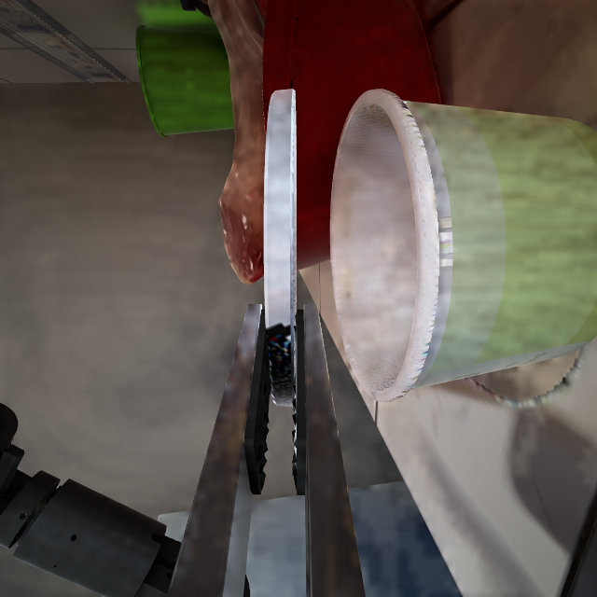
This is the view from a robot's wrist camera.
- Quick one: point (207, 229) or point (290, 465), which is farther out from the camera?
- point (290, 465)
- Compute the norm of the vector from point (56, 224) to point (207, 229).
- 1.7 feet
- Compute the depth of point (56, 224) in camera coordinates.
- 4.1 feet
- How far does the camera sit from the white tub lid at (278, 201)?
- 0.3 feet
